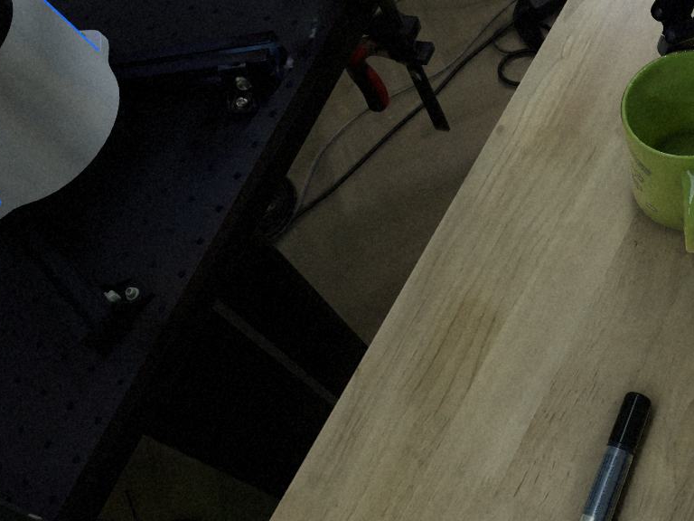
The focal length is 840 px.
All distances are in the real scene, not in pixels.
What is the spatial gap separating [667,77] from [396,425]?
30.6 cm

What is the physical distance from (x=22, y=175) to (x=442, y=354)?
339 millimetres

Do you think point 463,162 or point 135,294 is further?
point 463,162

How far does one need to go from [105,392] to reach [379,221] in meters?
0.950

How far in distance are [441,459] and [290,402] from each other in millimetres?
538

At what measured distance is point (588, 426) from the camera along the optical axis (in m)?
0.550

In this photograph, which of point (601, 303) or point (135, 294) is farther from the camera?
point (135, 294)

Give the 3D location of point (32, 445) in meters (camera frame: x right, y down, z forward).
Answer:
(-0.227, 0.133, 0.612)

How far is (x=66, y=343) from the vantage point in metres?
0.645

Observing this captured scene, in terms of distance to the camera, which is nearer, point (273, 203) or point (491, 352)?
point (491, 352)

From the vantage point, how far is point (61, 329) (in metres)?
0.653

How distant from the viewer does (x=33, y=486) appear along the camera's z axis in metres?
0.595

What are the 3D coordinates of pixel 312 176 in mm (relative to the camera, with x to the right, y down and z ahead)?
(-67, -161, 1618)

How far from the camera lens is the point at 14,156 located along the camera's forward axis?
24.35 inches

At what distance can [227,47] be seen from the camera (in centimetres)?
68.6

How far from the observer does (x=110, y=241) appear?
677mm

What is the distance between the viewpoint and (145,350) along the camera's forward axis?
613mm
